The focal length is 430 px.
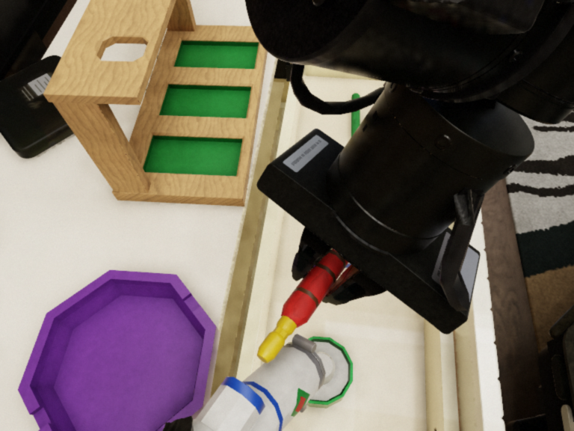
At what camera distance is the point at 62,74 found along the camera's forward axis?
0.32m

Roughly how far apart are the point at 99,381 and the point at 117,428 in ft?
0.13

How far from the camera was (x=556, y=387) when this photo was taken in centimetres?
51.7

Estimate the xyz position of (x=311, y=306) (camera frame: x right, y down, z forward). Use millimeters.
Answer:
(13, 50, 237)

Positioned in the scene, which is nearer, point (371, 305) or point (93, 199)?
point (93, 199)

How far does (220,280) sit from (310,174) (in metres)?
0.21

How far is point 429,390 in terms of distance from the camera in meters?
0.43

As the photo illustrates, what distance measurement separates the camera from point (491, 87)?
4.47 inches

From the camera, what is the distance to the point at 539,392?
0.66m

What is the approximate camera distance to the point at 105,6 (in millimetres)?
355

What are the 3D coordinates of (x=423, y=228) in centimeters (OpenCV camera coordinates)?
(5.4, 0.5, 17.0)

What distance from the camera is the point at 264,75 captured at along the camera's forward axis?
51.2cm

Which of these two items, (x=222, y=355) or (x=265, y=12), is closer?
(x=265, y=12)

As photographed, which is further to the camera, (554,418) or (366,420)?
(554,418)

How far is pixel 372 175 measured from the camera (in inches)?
6.46

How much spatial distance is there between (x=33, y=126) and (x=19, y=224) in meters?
0.11

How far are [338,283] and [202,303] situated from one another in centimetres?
17.6
